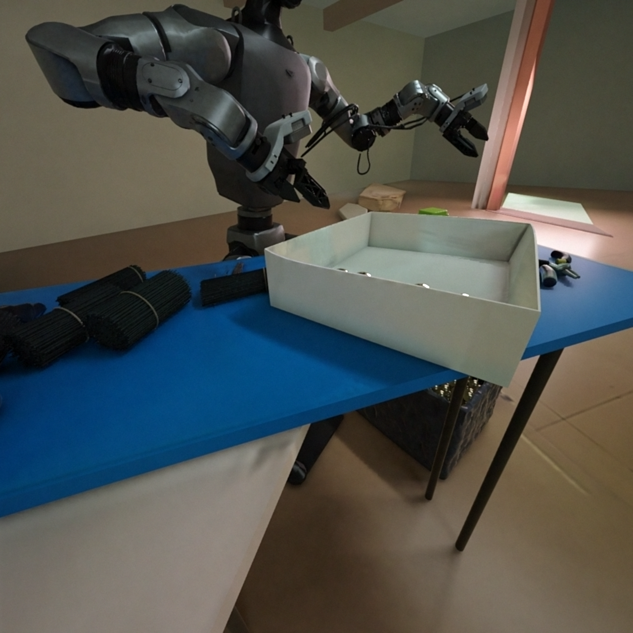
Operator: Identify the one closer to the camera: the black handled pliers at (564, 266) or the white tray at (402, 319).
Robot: the white tray
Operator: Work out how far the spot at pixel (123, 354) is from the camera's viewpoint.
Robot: approx. 0.301 m
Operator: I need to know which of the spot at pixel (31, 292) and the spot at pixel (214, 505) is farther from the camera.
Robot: the spot at pixel (31, 292)
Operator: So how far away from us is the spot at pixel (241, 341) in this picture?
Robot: approx. 0.311 m
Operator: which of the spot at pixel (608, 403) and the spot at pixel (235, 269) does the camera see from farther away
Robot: the spot at pixel (608, 403)
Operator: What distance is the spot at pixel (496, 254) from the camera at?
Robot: approx. 0.463 m
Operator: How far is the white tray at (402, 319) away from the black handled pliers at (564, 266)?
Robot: approx. 0.313 m
